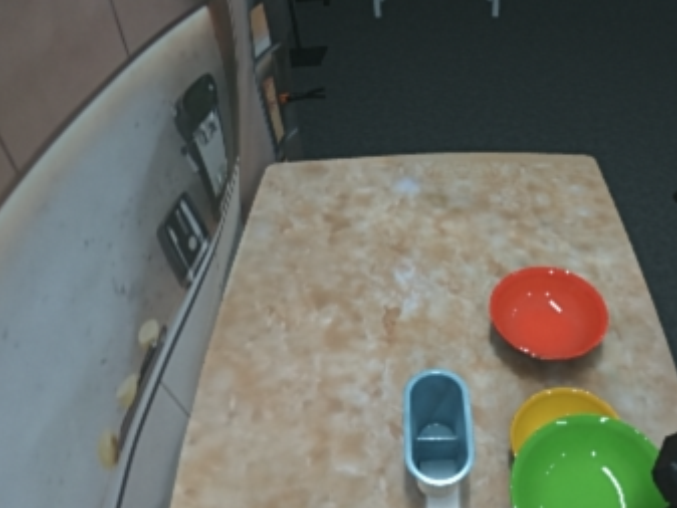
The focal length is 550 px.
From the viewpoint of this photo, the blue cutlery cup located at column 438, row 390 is 63.7 centimetres away.
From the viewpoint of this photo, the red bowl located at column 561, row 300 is 77.1 centimetres away.
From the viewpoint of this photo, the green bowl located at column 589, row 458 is 51.5 centimetres away.
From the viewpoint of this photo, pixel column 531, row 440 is 50.5 centimetres away.
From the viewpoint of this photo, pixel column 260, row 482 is 64.8 centimetres away.
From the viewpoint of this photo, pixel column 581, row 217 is 93.3 centimetres away.
